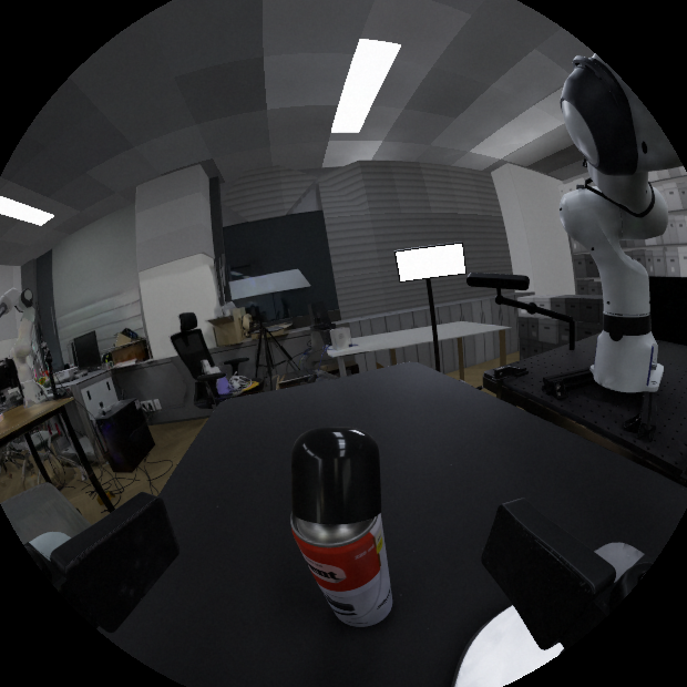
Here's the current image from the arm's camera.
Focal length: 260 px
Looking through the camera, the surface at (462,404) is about 51.2 cm away.
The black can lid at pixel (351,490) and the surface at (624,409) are 54.0 cm apart.
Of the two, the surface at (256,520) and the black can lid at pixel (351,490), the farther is the surface at (256,520).
